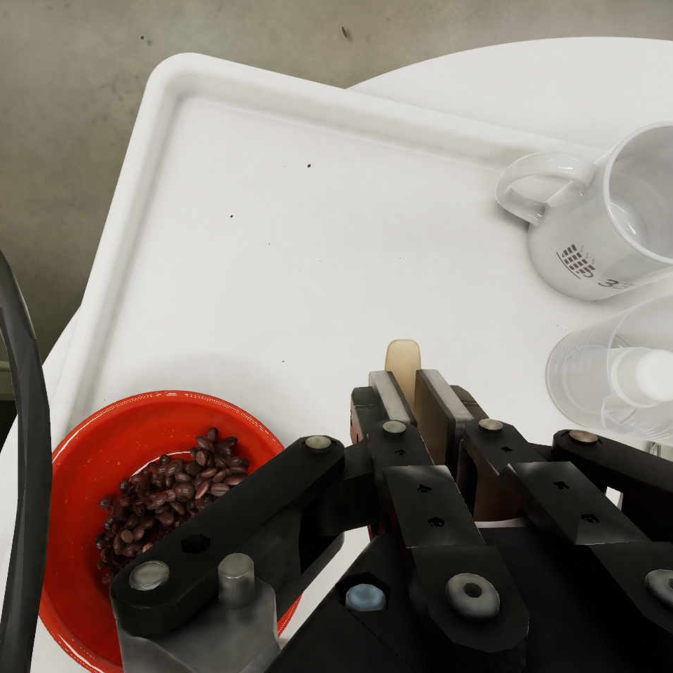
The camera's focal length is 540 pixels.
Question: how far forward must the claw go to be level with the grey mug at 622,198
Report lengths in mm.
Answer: 226 mm.

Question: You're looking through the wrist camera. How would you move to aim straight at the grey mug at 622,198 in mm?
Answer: 198 mm to the right, 46 mm up.

